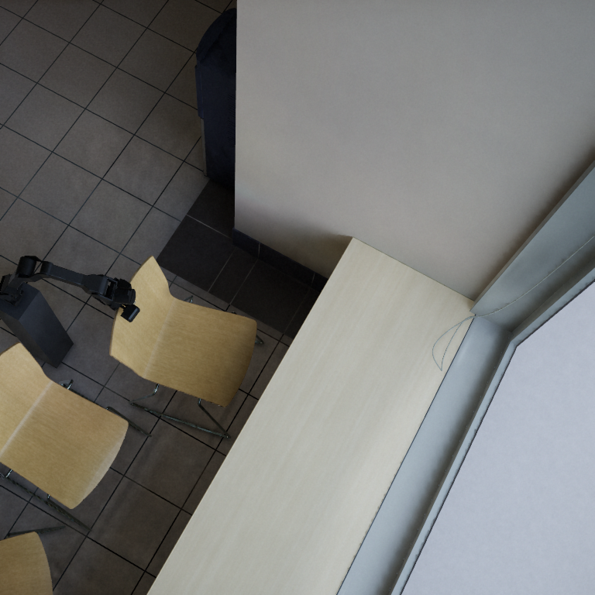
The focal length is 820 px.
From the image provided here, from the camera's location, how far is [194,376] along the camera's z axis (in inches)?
133.26

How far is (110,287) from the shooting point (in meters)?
2.869

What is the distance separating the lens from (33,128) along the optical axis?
165.81 inches

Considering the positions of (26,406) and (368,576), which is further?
(26,406)

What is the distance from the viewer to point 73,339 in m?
3.856

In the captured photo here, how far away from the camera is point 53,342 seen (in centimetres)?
359.4

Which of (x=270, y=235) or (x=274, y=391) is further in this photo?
(x=270, y=235)

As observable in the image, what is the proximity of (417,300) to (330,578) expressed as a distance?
1.111m

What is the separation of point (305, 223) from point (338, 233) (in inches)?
6.52

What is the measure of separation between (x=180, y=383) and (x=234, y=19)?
59.84 inches

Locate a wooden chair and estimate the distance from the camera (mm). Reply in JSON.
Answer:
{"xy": [216, 340], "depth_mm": 3439}

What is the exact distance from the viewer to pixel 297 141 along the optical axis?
2.908 meters

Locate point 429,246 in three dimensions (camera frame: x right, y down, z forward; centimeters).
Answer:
(49.9, -19.2, 308.5)

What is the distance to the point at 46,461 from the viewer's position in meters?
3.229

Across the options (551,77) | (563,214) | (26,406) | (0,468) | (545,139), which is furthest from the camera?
(0,468)

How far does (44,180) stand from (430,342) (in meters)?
2.157

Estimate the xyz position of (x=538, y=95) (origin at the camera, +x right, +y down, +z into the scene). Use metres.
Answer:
(0.619, -0.519, 2.100)

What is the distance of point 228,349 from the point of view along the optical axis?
3.424 m
